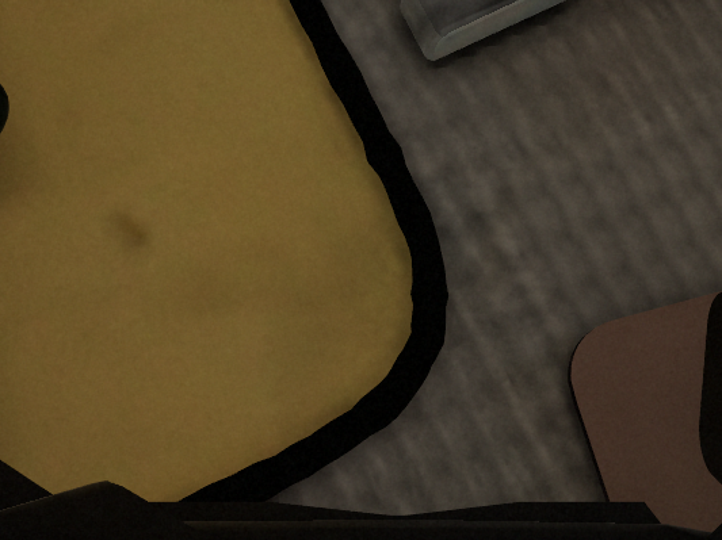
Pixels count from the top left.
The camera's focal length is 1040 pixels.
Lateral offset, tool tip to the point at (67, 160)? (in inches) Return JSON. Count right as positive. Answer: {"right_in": -2.2}
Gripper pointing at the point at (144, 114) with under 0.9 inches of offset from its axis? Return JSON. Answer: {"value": false}
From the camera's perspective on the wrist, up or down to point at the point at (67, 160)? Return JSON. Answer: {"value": "up"}
